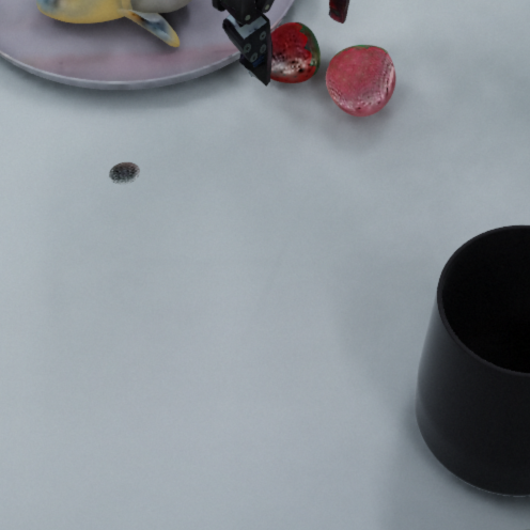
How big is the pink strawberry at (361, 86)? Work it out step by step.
Real size ≈ 5.5 cm
Opposite edges: (361, 44), (361, 116)
Apparent size = 116 − 44 = 72 px
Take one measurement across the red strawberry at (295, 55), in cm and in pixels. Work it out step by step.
Real size ≈ 4.5 cm
Opposite edges: (295, 22), (295, 83)
Apparent size = 83 − 22 = 61 px
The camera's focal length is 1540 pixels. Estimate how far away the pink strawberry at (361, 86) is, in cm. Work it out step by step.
Distance = focal length × real size / apparent size = 1540 × 5.5 / 72 = 117.6 cm
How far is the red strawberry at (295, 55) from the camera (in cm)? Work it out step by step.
Distance = focal length × real size / apparent size = 1540 × 4.5 / 61 = 113.6 cm
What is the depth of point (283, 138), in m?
1.112
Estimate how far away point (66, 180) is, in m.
1.077
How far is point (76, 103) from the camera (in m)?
1.127
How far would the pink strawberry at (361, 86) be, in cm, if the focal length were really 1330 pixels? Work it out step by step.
Distance = focal length × real size / apparent size = 1330 × 5.5 / 72 = 101.6 cm
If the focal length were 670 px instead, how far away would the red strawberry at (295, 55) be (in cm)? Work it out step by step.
Distance = focal length × real size / apparent size = 670 × 4.5 / 61 = 49.4 cm
